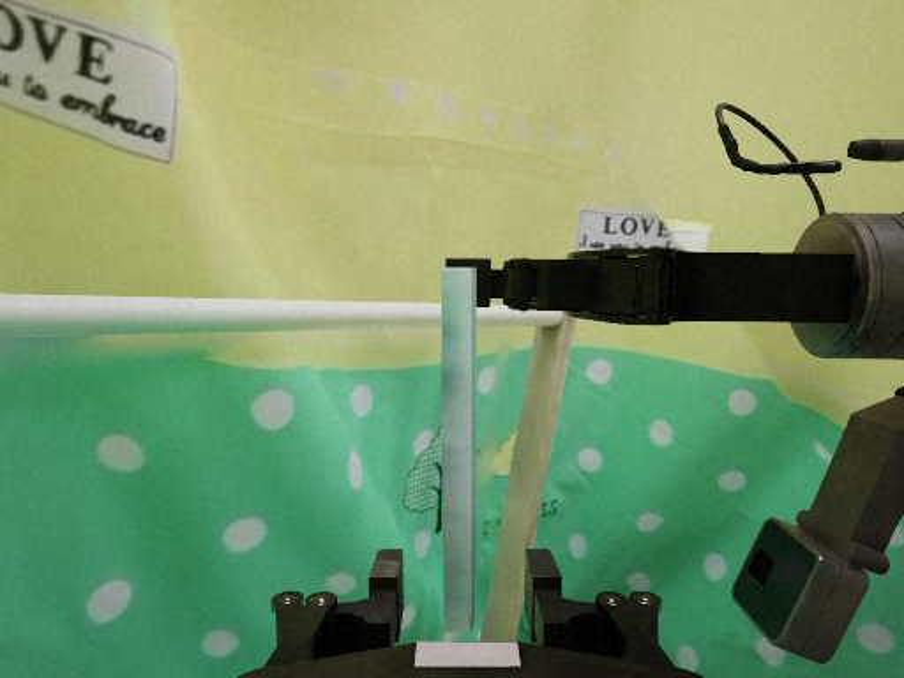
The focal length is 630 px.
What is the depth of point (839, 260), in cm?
22.7
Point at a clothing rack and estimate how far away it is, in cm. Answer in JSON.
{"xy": [23, 309], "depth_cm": 21.1}
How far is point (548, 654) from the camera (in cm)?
12.4
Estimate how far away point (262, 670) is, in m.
0.12
